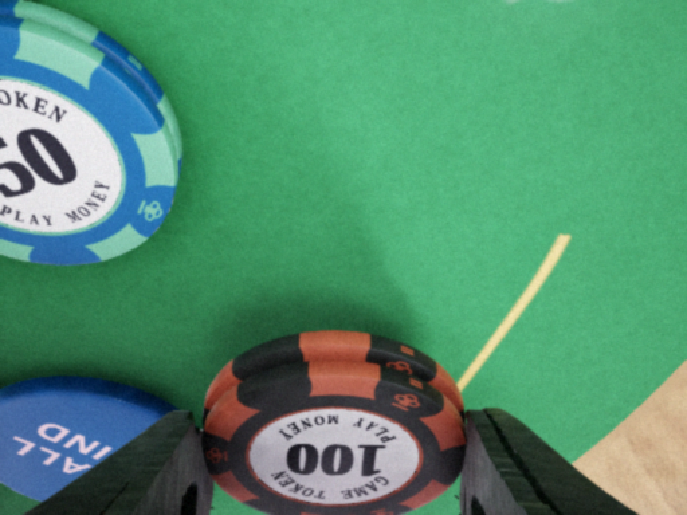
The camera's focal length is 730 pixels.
Straight-line distance, the black red poker chip located at x=342, y=439 to the blue green poker chip located at x=153, y=90: 0.055m.
Between the blue green poker chip located at x=153, y=90 and the spot at x=218, y=255, the one that lies farther from the camera is the spot at x=218, y=255.
The black red poker chip located at x=342, y=439 is at a depth of 0.106m.
The depth of the spot at x=161, y=40 is 0.093m.
The spot at x=353, y=373 appears at a camera distance of 0.097m.
